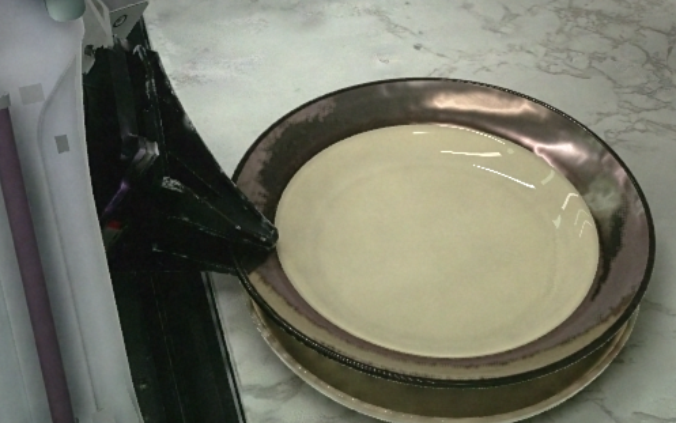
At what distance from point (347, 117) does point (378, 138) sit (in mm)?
21

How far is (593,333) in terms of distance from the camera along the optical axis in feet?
2.419

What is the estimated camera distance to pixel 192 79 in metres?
0.919

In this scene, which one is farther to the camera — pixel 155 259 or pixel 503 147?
pixel 503 147

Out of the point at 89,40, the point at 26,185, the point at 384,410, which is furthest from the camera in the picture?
the point at 89,40

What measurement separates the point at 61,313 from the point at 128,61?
0.342 meters

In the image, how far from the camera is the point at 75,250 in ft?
1.491

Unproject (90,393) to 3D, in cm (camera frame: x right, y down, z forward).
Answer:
(-7.6, 5.6, 46.4)

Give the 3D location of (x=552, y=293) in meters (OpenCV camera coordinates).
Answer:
(0.112, 0.043, 0.785)

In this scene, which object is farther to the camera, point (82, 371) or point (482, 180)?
point (482, 180)

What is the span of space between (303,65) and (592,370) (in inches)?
11.42

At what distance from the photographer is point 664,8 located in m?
0.988

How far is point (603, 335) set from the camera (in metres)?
0.733

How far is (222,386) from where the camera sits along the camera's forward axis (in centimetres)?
76.4

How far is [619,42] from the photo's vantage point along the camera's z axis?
961 millimetres

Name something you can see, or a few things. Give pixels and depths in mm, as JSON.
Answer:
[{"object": "cream plate", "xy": [429, 177], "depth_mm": 844}]

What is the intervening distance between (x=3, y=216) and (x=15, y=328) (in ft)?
0.113

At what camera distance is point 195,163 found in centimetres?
77.6
